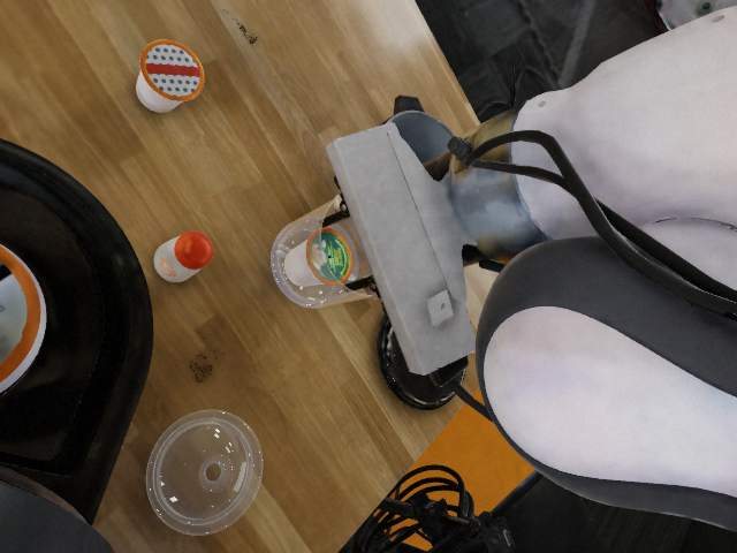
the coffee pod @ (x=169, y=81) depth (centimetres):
46.7
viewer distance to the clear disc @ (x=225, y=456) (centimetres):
45.6
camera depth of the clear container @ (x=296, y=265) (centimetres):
49.7
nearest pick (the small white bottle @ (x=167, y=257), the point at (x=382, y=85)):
small white bottle @ (x=167, y=257)
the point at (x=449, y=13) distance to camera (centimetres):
189.7
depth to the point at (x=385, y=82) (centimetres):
66.3
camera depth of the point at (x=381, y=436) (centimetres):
57.9
